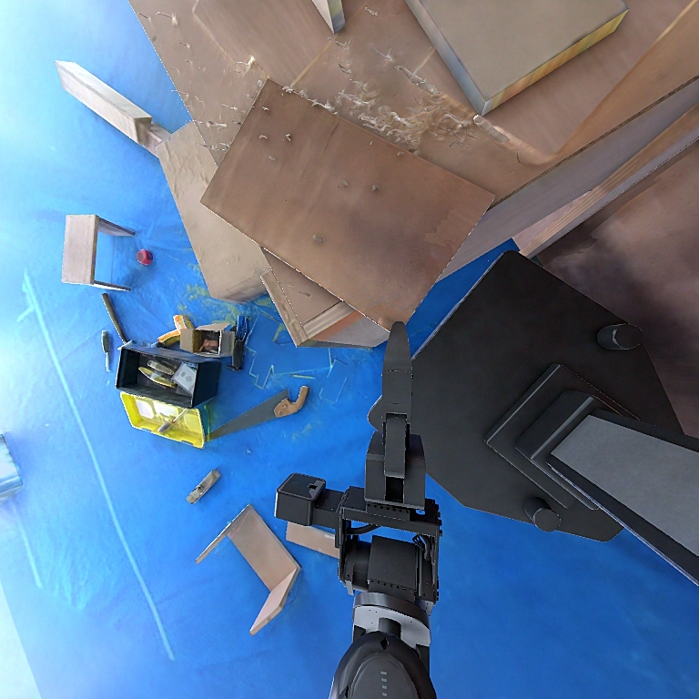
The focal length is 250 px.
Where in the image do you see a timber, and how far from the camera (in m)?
(140, 119), 1.129 m

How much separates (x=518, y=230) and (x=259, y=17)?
465mm

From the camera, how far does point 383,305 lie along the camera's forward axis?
0.257 metres

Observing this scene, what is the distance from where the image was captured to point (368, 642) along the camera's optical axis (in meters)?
0.191

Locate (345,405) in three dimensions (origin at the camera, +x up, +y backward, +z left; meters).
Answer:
(-0.227, -1.005, 0.017)

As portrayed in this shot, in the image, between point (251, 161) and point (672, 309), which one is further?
point (672, 309)

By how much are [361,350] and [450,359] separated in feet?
1.346

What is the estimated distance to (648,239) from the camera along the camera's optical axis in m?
0.522

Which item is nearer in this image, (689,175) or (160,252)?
(689,175)

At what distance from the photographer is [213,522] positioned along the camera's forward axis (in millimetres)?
1137

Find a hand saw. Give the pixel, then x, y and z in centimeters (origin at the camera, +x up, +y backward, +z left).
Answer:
(266, 410), at (-26.3, -107.6, 36.2)

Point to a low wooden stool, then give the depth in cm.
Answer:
(78, 272), 109.6 cm

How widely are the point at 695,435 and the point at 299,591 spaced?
4.722 ft

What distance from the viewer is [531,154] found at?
24.4cm

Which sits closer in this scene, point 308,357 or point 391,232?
point 391,232

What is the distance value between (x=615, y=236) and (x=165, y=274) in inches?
64.50

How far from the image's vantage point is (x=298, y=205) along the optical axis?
280 millimetres

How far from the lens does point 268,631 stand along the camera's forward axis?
1077 mm

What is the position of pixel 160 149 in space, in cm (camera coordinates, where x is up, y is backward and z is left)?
(75.0, -92.9, 70.9)

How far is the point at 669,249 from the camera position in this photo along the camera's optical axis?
498 millimetres
